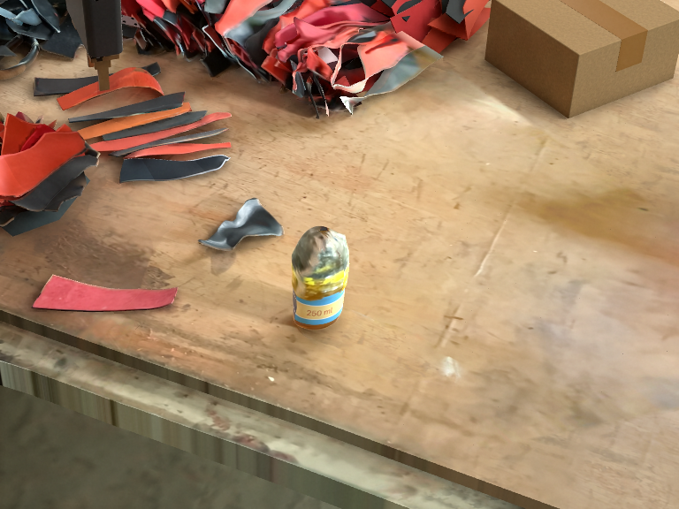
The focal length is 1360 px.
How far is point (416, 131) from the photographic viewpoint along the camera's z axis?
5.913 feet

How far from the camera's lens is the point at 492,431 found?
4.540 ft

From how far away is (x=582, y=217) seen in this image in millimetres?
1668

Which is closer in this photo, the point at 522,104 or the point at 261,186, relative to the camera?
the point at 261,186

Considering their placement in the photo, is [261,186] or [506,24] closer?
[261,186]

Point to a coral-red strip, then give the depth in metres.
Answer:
[208,119], 1.784 metres

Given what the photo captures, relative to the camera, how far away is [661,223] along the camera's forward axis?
5.463ft

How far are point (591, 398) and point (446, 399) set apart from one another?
6.01 inches

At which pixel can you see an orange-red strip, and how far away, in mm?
(129, 80), 1829 mm

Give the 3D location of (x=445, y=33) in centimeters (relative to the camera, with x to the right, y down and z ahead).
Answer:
(15.2, -31.9, 196.8)

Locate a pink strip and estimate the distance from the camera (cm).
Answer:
[86,297], 151.8 cm

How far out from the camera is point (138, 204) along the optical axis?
65.26 inches

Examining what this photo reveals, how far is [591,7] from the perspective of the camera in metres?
1.87

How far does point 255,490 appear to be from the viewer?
90.05 inches

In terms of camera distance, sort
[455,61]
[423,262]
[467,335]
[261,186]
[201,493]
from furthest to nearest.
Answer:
[201,493] > [455,61] > [261,186] > [423,262] > [467,335]

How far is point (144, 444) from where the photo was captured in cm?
236.1

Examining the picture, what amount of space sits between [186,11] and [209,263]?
472mm

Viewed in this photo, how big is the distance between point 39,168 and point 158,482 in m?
0.82

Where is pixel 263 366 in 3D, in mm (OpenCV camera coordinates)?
(-81, 119, 1446)

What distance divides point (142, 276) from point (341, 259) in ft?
0.84
